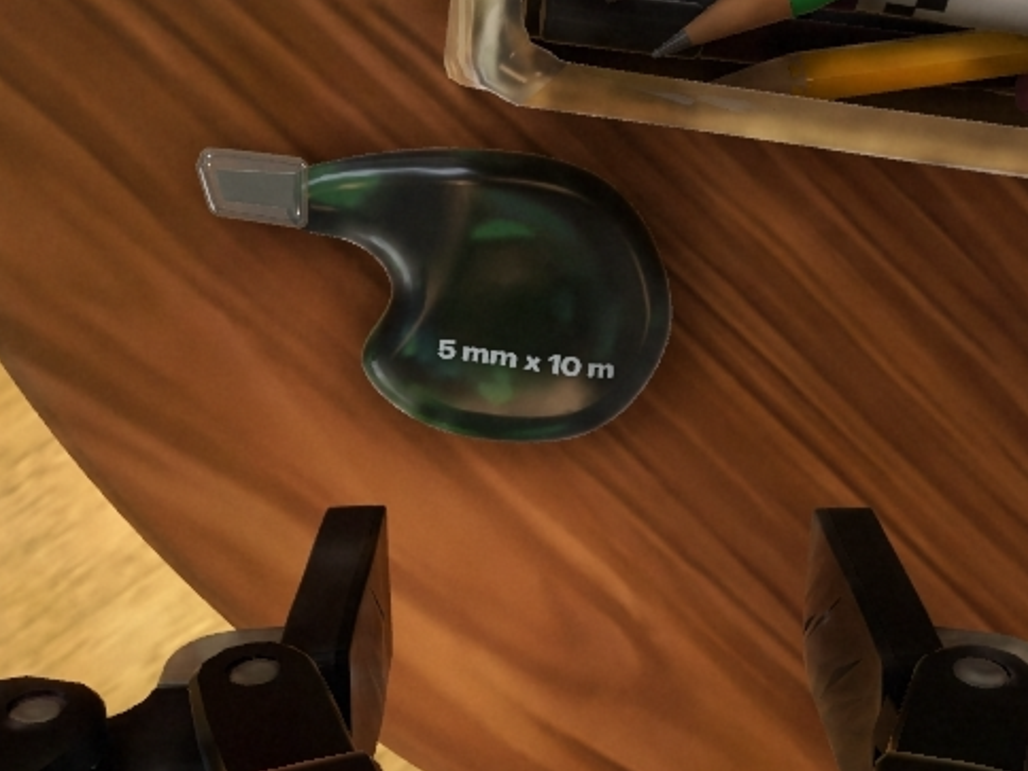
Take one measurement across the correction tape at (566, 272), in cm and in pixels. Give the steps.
True size ≈ 4.7 cm
Edge pixels: (433, 149), (433, 426)
Size in pixels = 426 - 149 = 277 px
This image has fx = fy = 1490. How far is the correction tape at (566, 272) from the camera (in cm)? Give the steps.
Depth = focal length * true size / size in pixels = 1490 * 4.7 / 277 = 25.3 cm
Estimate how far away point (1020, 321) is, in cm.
28.2
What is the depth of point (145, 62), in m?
0.255
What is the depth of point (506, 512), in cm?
28.1
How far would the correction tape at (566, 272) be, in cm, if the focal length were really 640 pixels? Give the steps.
Depth = focal length * true size / size in pixels = 640 * 4.7 / 277 = 10.9 cm
